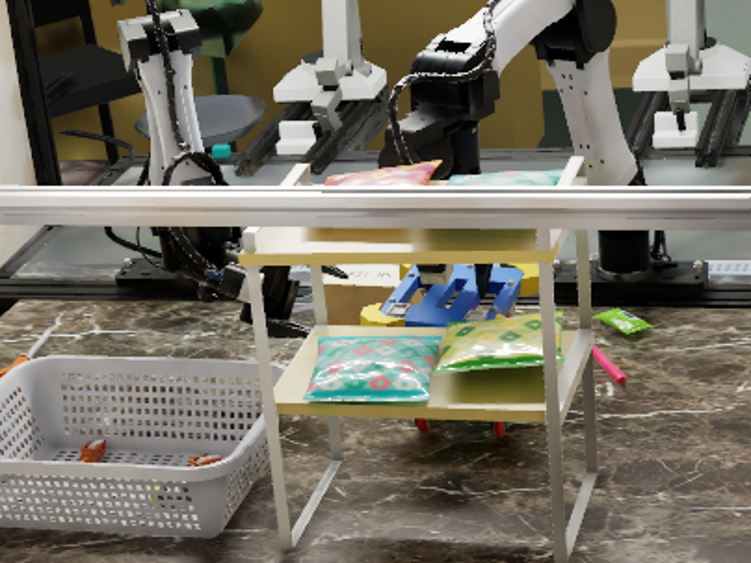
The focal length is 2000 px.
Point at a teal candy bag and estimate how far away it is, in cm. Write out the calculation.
Position in the image: (350, 365)
Endpoints: (314, 367), (433, 367)
Size in the image = 433 - 314 = 119 px
Real size ≈ 12.0 cm
Distance from the camera = focal length · real size / size in the image = 2000 · 12.0 / 119 = 201.7 cm
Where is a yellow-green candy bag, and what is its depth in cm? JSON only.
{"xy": [465, 346], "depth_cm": 200.0}
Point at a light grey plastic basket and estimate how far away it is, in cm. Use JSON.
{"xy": [216, 482], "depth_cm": 205.4}
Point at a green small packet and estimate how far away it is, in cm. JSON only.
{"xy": [612, 316], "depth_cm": 246.9}
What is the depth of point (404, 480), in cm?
217.8
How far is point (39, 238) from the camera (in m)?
3.056
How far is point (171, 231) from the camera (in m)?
2.370
